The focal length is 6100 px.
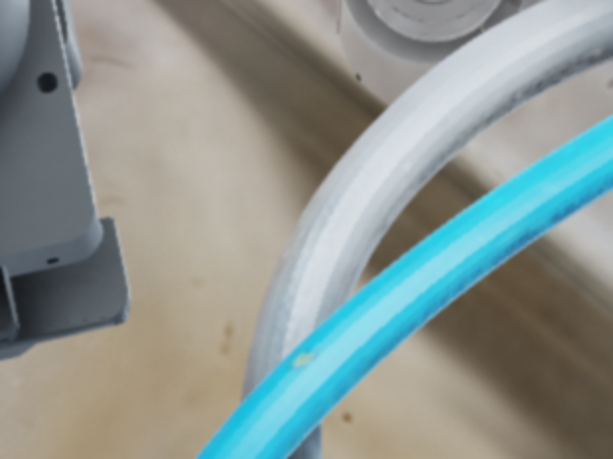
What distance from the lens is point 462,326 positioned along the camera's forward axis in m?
1.60

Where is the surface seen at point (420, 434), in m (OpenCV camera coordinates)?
(0.032, 0.057, 1.699)

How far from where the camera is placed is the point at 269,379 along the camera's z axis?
3.926ft

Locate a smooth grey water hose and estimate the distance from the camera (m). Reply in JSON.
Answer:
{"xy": [590, 30], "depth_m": 1.274}

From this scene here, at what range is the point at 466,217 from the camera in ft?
4.00

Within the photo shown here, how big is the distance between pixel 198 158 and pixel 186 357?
0.11 meters

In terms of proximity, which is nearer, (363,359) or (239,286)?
(363,359)

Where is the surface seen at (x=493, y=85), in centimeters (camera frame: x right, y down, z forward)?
(3.9, -3.0, 125.5)

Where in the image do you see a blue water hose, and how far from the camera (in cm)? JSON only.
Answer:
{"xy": [341, 353], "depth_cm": 119.7}

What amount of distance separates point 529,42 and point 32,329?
0.17 m

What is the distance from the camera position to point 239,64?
5.112ft

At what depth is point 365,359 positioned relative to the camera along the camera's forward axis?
119.9 centimetres

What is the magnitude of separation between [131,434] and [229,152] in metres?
0.14

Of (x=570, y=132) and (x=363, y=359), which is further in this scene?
(x=570, y=132)

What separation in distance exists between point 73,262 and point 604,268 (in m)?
0.35

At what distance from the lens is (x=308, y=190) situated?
1604 millimetres

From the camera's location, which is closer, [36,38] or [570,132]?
[36,38]

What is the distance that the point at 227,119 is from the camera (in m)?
1.59

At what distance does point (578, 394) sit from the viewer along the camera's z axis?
1.58 metres
